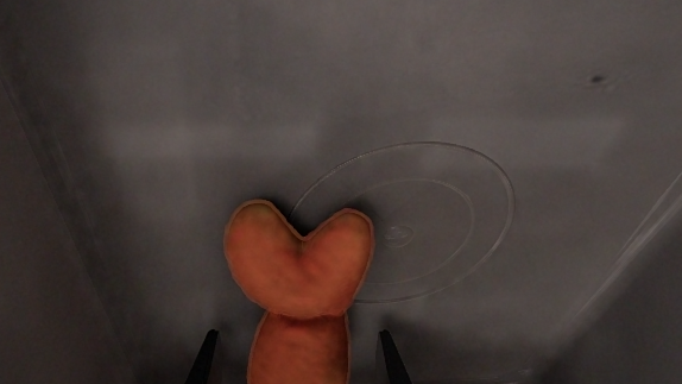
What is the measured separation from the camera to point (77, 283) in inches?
3.78

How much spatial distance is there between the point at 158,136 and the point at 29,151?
0.024m

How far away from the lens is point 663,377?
12.1cm

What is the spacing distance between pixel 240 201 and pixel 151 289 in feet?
0.132

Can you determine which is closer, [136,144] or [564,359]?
[136,144]

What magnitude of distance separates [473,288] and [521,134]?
5.5 centimetres

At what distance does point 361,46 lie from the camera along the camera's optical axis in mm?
74

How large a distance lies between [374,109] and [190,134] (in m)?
0.036

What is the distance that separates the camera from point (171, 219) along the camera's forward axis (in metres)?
0.094

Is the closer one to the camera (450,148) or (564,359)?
(450,148)

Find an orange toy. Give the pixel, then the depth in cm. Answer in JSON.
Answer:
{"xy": [267, 260], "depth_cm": 8.7}

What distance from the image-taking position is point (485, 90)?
84mm

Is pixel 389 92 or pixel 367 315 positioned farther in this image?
pixel 367 315

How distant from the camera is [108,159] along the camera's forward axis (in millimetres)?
81

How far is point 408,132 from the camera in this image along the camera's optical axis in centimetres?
8.8

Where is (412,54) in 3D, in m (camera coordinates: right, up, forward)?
(0.012, 0.024, 0.076)

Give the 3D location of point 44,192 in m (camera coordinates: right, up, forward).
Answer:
(-0.059, 0.000, 0.080)

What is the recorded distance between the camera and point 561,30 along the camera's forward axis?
0.078 meters
